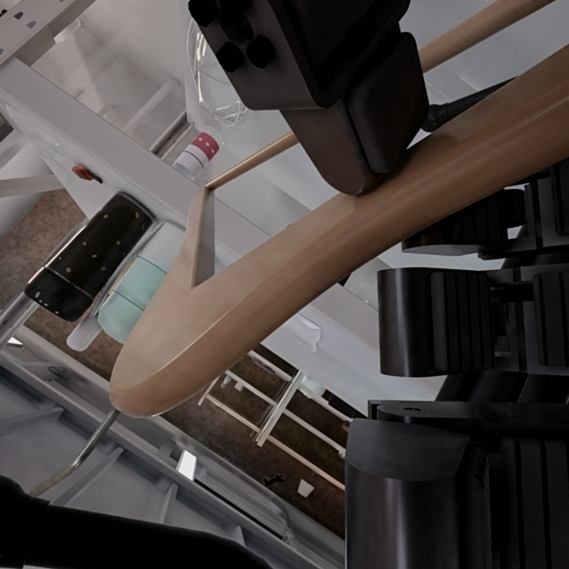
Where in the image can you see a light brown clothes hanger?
[443,173]

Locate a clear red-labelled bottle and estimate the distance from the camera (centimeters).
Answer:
(201, 157), 112.2 centimeters

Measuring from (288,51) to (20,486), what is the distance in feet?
0.383

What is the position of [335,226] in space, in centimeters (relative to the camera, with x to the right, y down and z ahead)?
(1.1, -1.2, 8.4)

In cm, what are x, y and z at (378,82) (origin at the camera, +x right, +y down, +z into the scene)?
(1.6, -3.4, 6.7)

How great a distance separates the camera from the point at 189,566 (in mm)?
105

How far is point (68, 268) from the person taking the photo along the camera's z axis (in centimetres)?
54.3

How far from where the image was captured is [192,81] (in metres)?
1.028

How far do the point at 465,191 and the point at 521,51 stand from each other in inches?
44.82

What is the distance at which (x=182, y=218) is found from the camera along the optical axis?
1.776ft

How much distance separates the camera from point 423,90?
0.077 metres

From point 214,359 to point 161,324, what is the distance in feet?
0.145

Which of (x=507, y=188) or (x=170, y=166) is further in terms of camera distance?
(x=507, y=188)

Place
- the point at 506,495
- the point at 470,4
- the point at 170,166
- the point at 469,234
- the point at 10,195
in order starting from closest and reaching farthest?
1. the point at 506,495
2. the point at 469,234
3. the point at 170,166
4. the point at 10,195
5. the point at 470,4

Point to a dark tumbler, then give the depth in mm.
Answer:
[81, 277], 549 mm

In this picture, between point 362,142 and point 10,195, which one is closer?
point 362,142

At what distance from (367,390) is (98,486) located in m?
0.546

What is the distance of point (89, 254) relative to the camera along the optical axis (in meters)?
0.554

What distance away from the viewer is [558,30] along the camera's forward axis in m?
0.865

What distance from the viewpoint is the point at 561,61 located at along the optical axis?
2.49 inches
